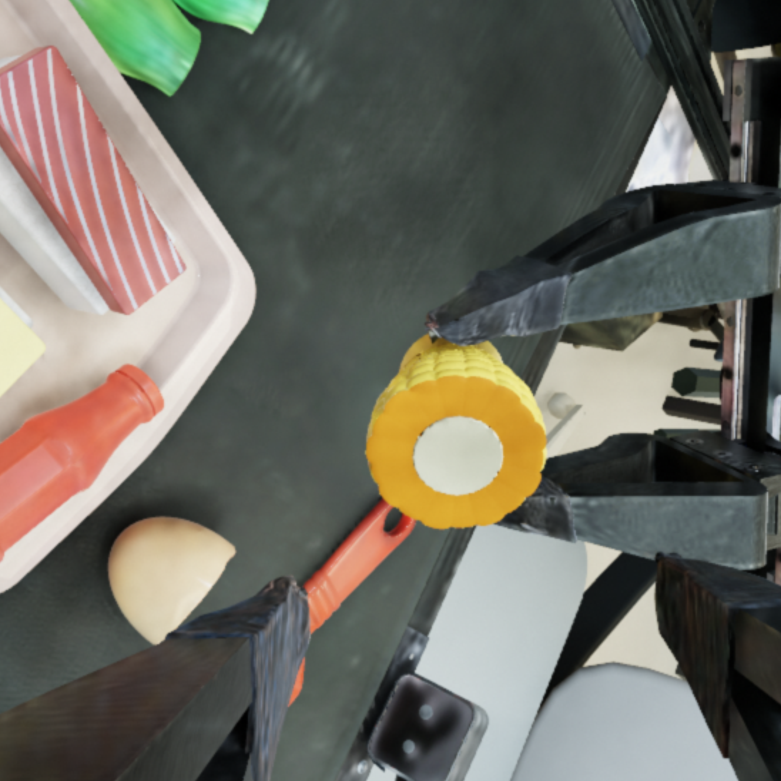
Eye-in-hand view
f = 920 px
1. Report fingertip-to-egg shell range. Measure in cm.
Roughly 19.4 cm.
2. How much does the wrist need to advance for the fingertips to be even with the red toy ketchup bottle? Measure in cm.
Estimated 12.2 cm.
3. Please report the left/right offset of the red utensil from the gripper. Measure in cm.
3.8 cm to the left to line up with the red utensil.
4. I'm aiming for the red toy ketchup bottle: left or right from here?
I'd say left.
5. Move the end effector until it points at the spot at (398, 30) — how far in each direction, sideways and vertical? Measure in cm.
Roughly 1.8 cm to the left and 7.6 cm up.
